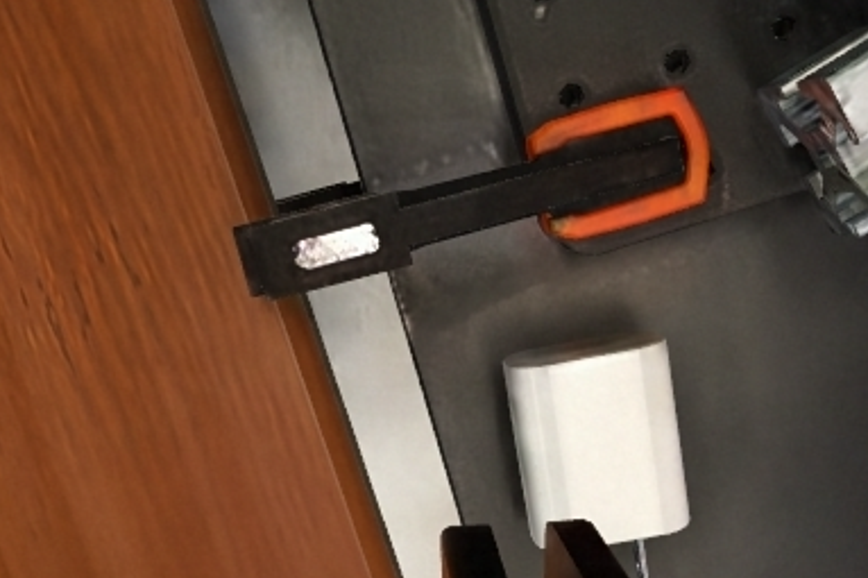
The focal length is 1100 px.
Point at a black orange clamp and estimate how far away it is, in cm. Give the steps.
Location: (642, 162)
Opposite edges: (243, 271), (706, 139)
Size in pixels = sqrt((706 - 243)^2 + (271 - 139)^2) = 481 px
Physical size ≈ 11.0 cm
Distance = focal length * physical size / size in pixels = 1100 * 11.0 / 481 = 25.2 cm
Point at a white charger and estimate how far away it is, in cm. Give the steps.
Location: (603, 415)
Opposite edges: (582, 340), (614, 543)
Size in pixels = sqrt((614 - 582)^2 + (543 - 340)^2) = 206 px
Physical size ≈ 5.0 cm
Distance = focal length * physical size / size in pixels = 1100 * 5.0 / 206 = 26.7 cm
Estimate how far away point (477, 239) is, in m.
0.28
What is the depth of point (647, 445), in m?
0.26
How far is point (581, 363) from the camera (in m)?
0.26
